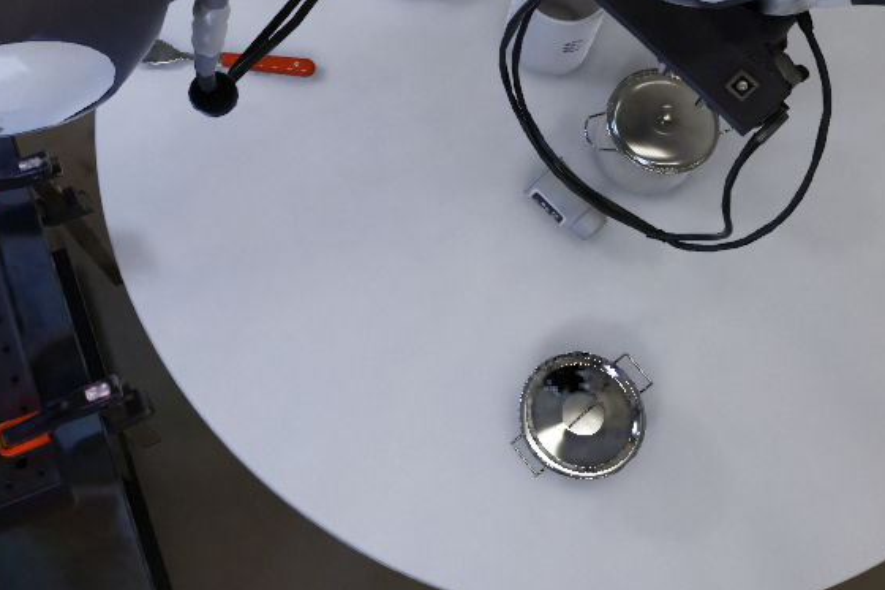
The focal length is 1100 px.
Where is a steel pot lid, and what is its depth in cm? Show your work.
Position in the image: (591, 442)
Edge pixels: (518, 415), (646, 415)
Span in pixels = 646 - 518 = 128 px
Real span ≈ 10.1 cm
Distance = focal length · real span / span in pixels = 1100 · 10.1 / 128 = 86.8 cm
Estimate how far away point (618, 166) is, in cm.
96.1
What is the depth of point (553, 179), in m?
0.944
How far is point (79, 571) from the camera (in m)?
0.821
